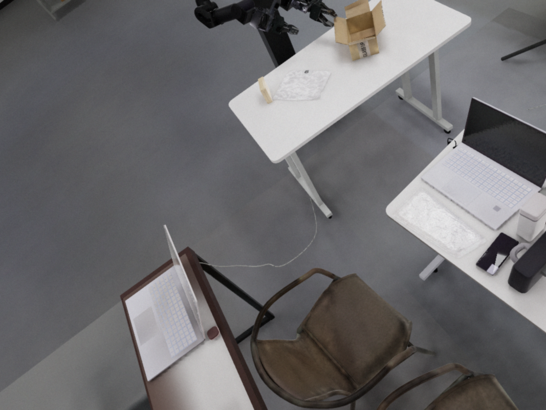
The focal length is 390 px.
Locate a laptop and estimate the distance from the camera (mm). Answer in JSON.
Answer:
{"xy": [493, 154], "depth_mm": 1547}

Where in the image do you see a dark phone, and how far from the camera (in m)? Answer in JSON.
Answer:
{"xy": [495, 261], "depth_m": 1.367}

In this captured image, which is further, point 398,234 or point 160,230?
point 160,230

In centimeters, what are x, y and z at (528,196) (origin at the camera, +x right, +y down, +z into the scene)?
(94.9, -3.3, 143.9)

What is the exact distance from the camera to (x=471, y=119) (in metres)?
1.555

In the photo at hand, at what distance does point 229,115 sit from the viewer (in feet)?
11.442

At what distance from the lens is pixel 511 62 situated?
2630 mm

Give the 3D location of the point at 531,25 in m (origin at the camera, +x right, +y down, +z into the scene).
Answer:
(1.824, -1.260, 2.726)

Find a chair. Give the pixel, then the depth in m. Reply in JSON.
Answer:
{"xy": [349, 365], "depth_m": 1.657}

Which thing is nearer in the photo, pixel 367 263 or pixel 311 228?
pixel 367 263

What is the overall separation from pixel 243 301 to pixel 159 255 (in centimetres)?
84.1

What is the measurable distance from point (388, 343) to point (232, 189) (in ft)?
5.706

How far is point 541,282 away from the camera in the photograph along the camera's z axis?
4.235 ft

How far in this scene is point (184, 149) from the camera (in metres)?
3.474

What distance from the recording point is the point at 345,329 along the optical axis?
5.696ft

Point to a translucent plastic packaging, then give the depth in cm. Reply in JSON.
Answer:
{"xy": [304, 80], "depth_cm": 210.2}

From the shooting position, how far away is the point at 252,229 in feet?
8.998

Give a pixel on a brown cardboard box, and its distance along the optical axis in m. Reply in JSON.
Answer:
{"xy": [352, 33], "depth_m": 2.146}

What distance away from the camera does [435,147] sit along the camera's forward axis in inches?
99.02

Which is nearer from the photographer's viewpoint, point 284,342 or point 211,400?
point 211,400

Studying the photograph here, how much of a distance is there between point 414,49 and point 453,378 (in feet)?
5.208

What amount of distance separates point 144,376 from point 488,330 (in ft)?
5.149
